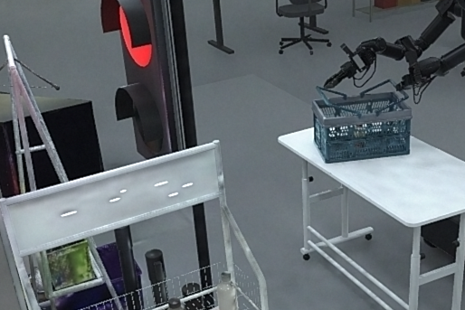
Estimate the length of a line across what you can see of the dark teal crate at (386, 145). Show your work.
Real size ~ 50.5 cm
Edges: (314, 125), (412, 116)
Apparent size = sqrt((412 - 314)**2 + (125 - 116)**2) = 98 px
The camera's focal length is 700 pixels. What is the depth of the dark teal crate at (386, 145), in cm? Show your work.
Depth = focal length * real size / apparent size = 700 * 50.5 / 98 = 360.7 cm
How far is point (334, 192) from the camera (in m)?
4.029
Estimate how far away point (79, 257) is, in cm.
322.8
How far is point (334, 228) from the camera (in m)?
4.458
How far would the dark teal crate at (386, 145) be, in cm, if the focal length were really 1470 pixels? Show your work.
Depth = focal length * real size / apparent size = 1470 * 50.5 / 98 = 757.5 cm
